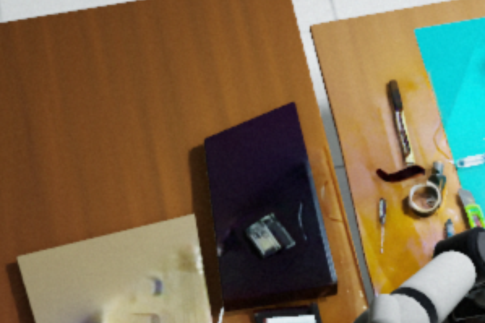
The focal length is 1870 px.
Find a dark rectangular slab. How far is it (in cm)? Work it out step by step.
Position in the image: (236, 156)
Endpoints: (212, 214), (317, 198)
Span in pixels = √((317 - 212)² + (214 - 198)²) = 106 px
True span ≈ 15.1 cm
Distance = focal length · true span / span in pixels = 1870 · 15.1 / 106 = 266.4 cm
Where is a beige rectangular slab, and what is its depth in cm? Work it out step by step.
Position in the image: (167, 301)
Endpoints: (34, 320), (205, 278)
Span in pixels = √((205 - 34)² + (320 - 278)²) = 176 px
True span ≈ 24.6 cm
Distance = focal length · true span / span in pixels = 1870 · 24.6 / 176 = 261.4 cm
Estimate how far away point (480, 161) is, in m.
2.679
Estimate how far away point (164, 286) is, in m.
2.614
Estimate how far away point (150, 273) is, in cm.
262.7
